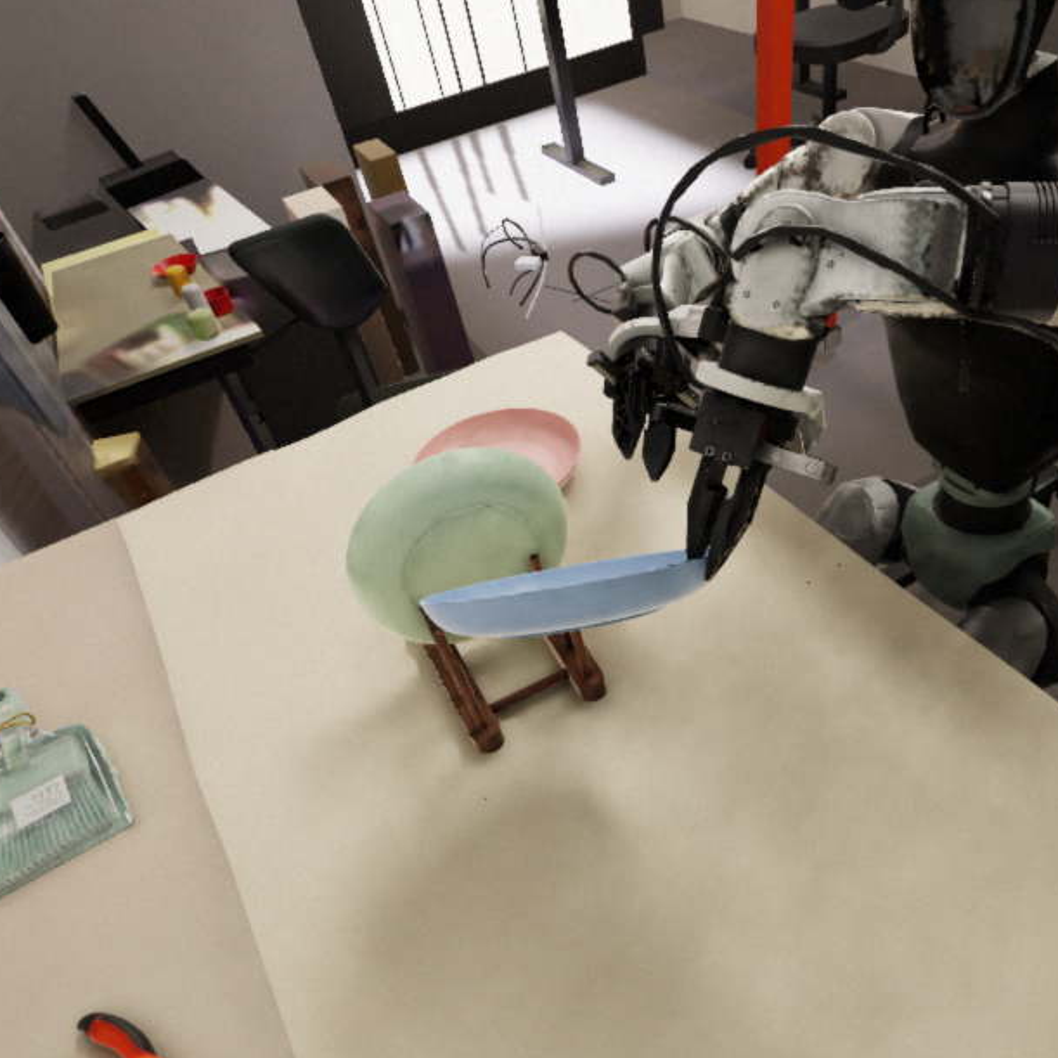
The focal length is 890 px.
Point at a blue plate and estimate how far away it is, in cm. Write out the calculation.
Location: (454, 612)
Endpoints: (434, 622), (704, 575)
Apparent size = √((704 - 434)² + (622 - 575)²) = 274 px
Real size ≈ 15.8 cm
Distance from the camera = focal length · real size / apparent size = 890 · 15.8 / 274 = 51.3 cm
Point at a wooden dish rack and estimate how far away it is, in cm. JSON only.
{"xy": [487, 740], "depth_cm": 70.9}
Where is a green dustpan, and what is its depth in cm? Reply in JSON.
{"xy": [11, 797], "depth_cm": 72.6}
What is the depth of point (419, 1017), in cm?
57.9
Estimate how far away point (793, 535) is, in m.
0.85
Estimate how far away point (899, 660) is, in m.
0.73
